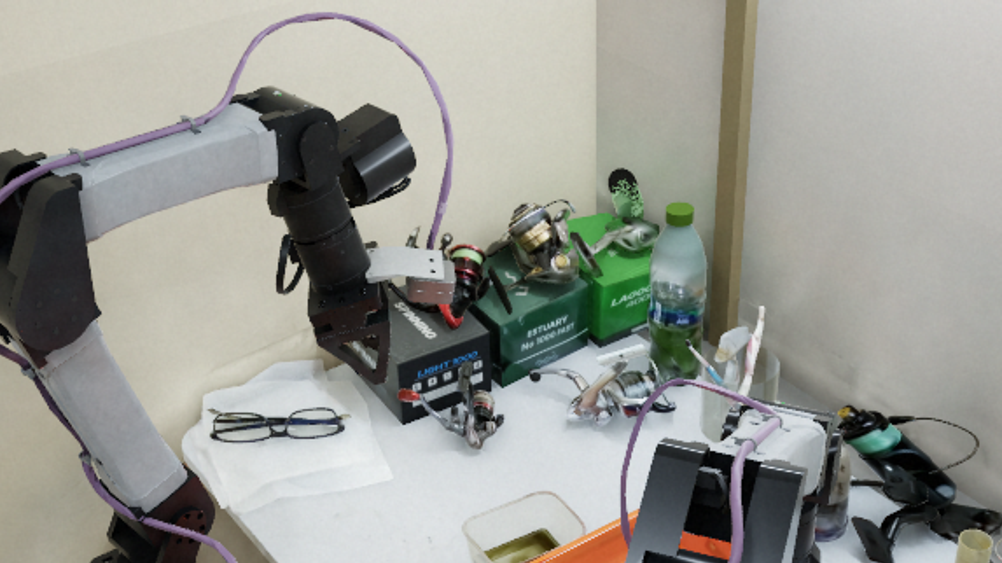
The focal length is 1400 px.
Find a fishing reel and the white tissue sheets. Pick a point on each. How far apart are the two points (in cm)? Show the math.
Fishing reel: pixel (628, 401), depth ≈ 153.3 cm
White tissue sheets: pixel (305, 383), depth ≈ 163.5 cm
Gap in the image plane ≈ 37.1 cm
Depth gap = 163.5 − 153.3 = 10.2 cm
Distance = √(gap in the image plane² + depth gap²) = √(37.1² + 10.2²) = 38.5 cm
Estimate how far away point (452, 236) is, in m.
1.657
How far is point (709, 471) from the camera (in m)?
0.849
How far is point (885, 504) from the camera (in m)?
1.431
